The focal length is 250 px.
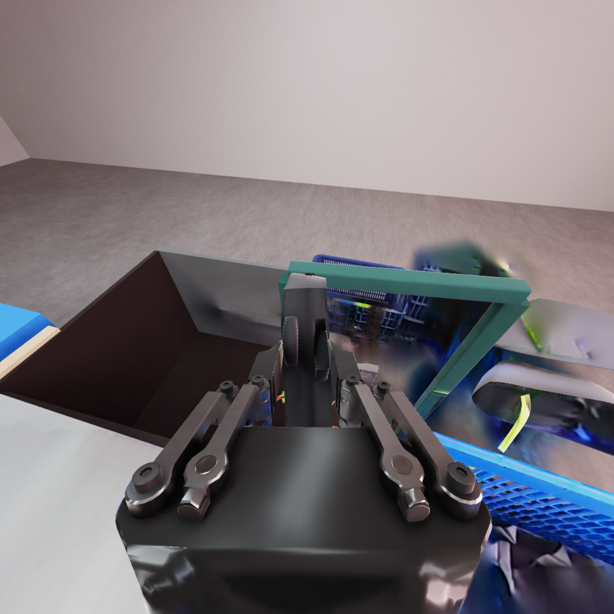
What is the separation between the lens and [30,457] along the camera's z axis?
449mm

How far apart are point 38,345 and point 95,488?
43.5 centimetres

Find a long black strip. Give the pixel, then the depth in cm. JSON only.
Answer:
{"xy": [299, 363], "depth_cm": 16.8}

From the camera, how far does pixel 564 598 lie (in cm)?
64.7

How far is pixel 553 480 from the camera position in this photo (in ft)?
1.796

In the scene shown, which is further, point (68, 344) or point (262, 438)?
point (68, 344)

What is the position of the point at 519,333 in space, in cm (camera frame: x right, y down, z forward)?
(88.3, 10.8, 102.3)

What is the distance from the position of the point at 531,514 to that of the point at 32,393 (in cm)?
137.8

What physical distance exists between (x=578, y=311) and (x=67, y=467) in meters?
1.811

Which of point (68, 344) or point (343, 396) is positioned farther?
point (68, 344)

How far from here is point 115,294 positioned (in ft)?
2.609

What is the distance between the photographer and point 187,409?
1006 mm

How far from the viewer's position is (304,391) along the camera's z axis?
0.538 ft

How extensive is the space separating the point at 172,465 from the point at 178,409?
1.125 m

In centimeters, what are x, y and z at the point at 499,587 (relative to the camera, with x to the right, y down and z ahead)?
(51.9, 75.5, 66.3)

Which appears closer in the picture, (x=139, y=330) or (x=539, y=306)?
(x=139, y=330)

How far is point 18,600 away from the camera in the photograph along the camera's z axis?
13.08 inches

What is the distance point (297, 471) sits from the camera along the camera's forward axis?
0.231 feet
